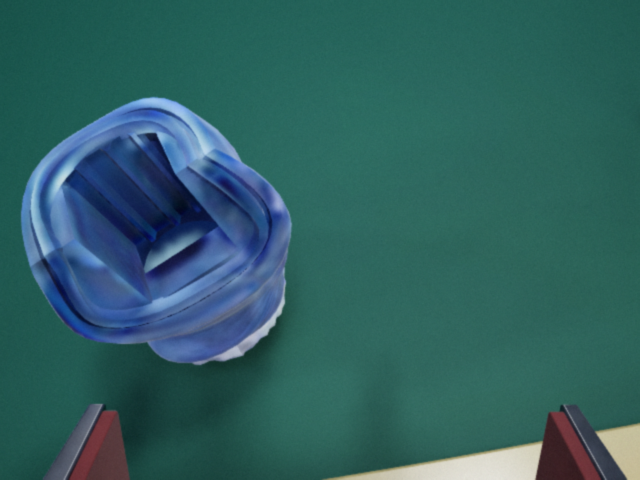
I want to know how far pixel 337,125 is from the camera. Report lengths in centimeters. Just the number. -> 32.6
Any idea how far pixel 382,19 is from pixel 495,300, in centimeters? Just the number. -> 17.6
Along the viewing direction, how far away is pixel 608,162, in centimeters? Just the number. -> 31.3
What's farther from the viewpoint: pixel 169,209 or pixel 382,19? -> pixel 382,19
Give me the depth of pixel 354,445. Report lengths in centimeters. Just the number. -> 27.1
Find the depth of pixel 495,300. Report lengths in centimeters. Just the number. -> 29.1
How far into the scene is pixel 494,374, counting from the camera, in centimeters? Just the number. -> 27.9
